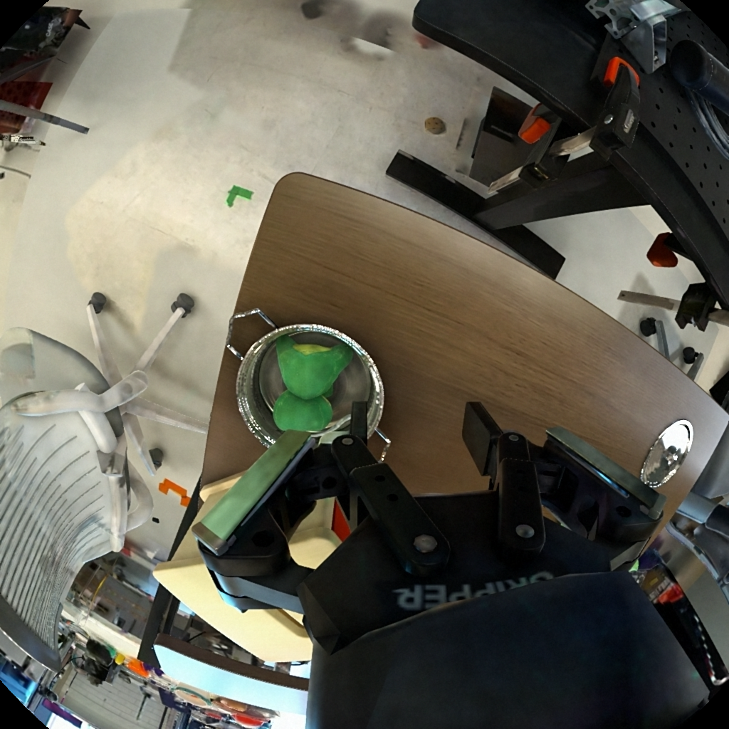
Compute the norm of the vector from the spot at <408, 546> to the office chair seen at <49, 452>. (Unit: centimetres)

63

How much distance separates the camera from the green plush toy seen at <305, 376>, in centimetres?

21

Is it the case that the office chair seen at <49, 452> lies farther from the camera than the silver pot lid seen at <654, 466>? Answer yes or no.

Yes

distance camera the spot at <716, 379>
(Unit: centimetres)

101

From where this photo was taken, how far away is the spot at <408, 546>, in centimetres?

7

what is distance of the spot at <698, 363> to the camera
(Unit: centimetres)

86

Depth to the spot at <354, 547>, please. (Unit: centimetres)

7

